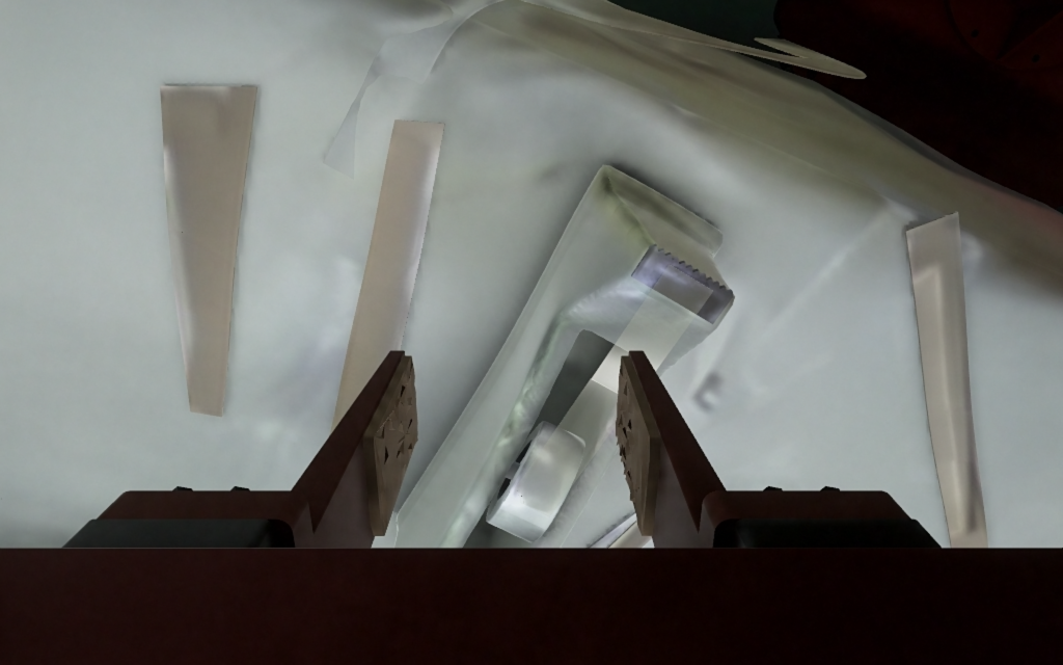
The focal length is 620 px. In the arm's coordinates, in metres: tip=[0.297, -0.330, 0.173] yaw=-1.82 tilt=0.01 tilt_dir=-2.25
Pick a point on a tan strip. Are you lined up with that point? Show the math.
Tan strip: at (945, 383)
Spot straight below the gripper: (522, 247)
Gap right in the picture: about 0.222 m
Gap up in the picture: about -0.071 m
Picture right, in the arm's axes = (cos(yaw), sin(yaw)) = (cos(-1.82), sin(-1.82)) = (-0.247, -0.969)
Picture up, in the arm's axes = (-sin(yaw), cos(yaw)) = (0.969, -0.247)
Move = gap right * picture right + gap up * picture up = 0.222 * (-0.247, -0.969) + (-0.071) * (0.969, -0.247) = (-0.124, -0.198) m
New position = tip + move = (0.297, -0.330) + (-0.124, -0.198) = (0.173, -0.528) m
Length of the move = sqrt((-0.124)^2 + (-0.198)^2) = 0.234 m
Lined up (within 0.02 m)? 0.234 >= 0.02, so no
